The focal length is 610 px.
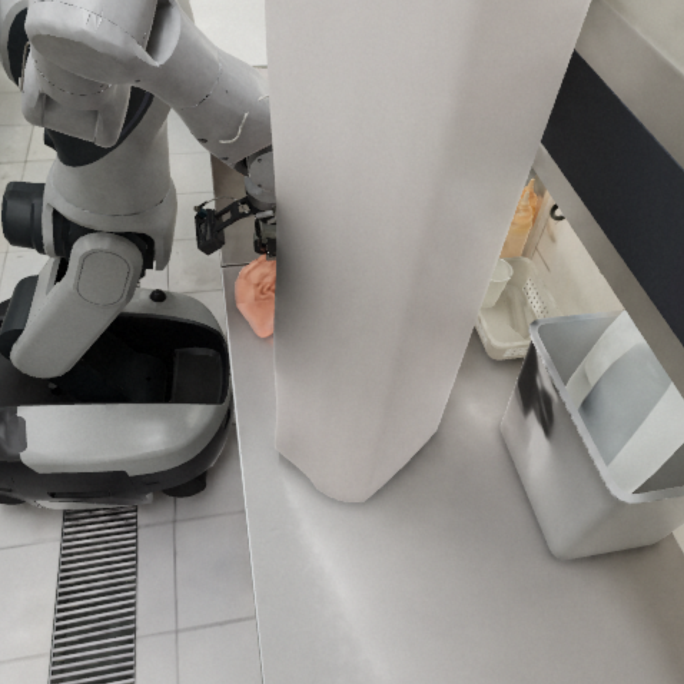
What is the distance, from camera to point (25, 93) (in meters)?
0.760

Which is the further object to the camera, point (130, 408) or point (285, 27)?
point (130, 408)

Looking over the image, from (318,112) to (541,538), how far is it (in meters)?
0.672

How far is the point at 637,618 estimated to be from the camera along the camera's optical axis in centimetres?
79.3

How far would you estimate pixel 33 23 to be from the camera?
0.524m

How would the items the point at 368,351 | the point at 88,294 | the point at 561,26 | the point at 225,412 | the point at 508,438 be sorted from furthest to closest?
the point at 225,412
the point at 88,294
the point at 508,438
the point at 368,351
the point at 561,26

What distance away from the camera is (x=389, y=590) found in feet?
2.605

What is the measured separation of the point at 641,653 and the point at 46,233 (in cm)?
122.5

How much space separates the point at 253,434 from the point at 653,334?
0.594 metres

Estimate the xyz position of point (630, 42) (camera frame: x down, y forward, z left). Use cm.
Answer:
(-24.7, 50.5, -23.7)

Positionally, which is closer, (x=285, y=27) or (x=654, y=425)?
(x=285, y=27)

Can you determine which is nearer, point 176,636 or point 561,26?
point 561,26

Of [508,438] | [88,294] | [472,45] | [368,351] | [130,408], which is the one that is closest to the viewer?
[472,45]

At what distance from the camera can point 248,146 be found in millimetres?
758

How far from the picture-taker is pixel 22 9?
0.820 meters

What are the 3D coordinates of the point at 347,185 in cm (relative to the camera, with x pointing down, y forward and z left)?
(-12.2, 47.8, -0.4)

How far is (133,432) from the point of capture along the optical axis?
1.505m

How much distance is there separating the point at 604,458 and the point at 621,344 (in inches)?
5.47

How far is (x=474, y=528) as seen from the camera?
85.7cm

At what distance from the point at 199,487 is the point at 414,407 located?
111.4cm

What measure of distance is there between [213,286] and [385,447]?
5.547 feet

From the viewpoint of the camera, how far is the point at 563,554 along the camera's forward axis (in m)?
0.820

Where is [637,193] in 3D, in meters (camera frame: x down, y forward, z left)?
(-0.124, 0.512, -0.247)
